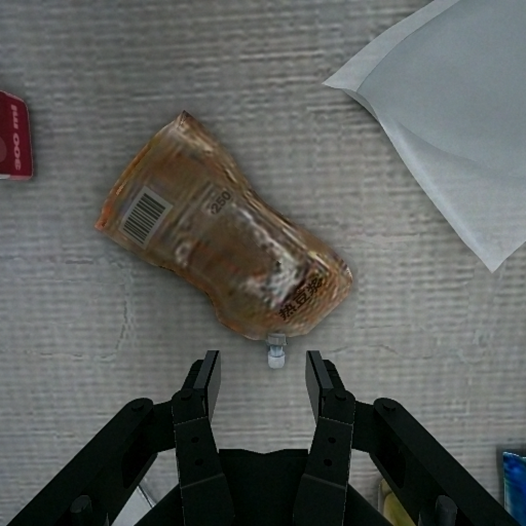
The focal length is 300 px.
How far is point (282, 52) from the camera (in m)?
0.208
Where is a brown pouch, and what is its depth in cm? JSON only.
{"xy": [228, 246], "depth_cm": 20.5}
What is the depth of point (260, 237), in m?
0.206
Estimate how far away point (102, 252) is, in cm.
24.1
